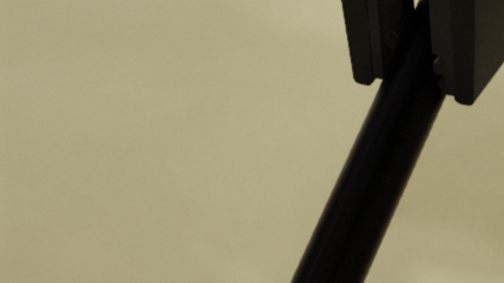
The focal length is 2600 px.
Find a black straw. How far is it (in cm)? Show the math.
Position in the image: (344, 218)
Endpoints: (358, 133), (417, 160)
Size in the image = sqrt((417 - 358)**2 + (160 - 133)**2) = 65 px
True size ~ 1.1 cm
Distance = focal length * true size / size in the image = 2600 * 1.1 / 65 = 44.0 cm
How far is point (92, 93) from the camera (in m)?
0.67
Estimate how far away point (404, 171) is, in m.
0.45
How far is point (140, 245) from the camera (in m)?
0.59
